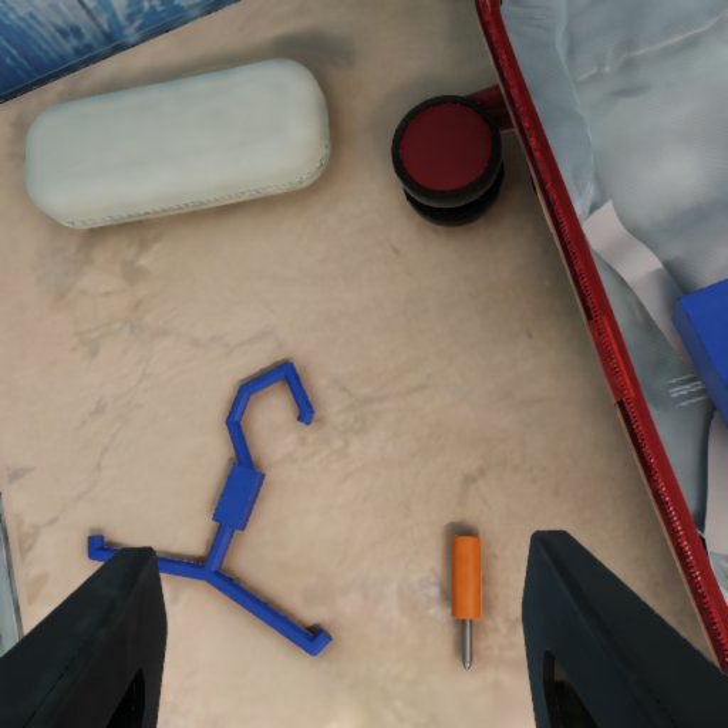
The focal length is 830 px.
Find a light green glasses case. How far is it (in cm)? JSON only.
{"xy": [245, 150], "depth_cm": 44.4}
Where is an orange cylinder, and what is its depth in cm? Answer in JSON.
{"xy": [468, 573], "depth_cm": 39.6}
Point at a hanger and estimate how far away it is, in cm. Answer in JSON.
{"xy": [232, 506], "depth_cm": 43.5}
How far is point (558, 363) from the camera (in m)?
0.426
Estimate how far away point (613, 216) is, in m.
0.416
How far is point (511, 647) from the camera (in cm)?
39.8
